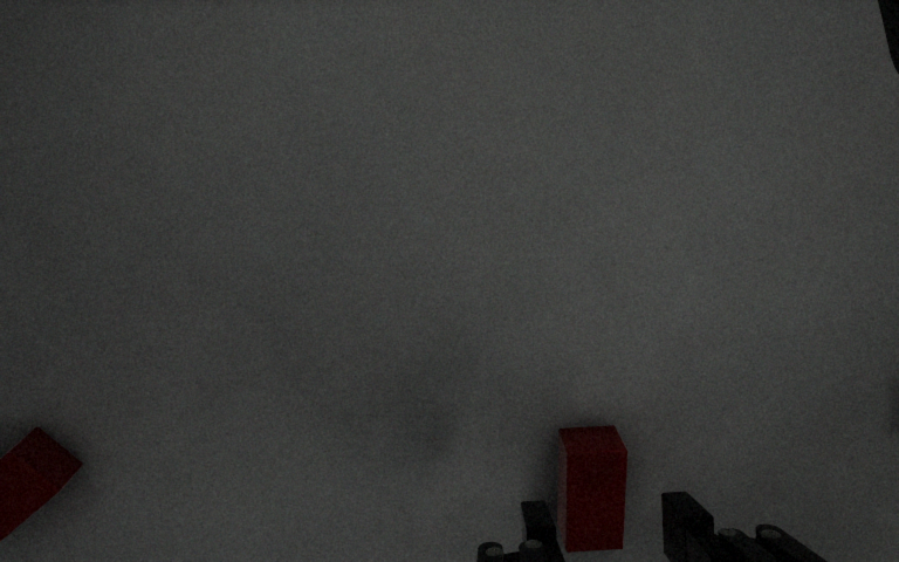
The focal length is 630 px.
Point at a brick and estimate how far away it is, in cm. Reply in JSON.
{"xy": [588, 484], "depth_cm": 20.7}
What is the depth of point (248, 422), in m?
0.215
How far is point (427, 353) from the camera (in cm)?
20.9
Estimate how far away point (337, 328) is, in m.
0.205
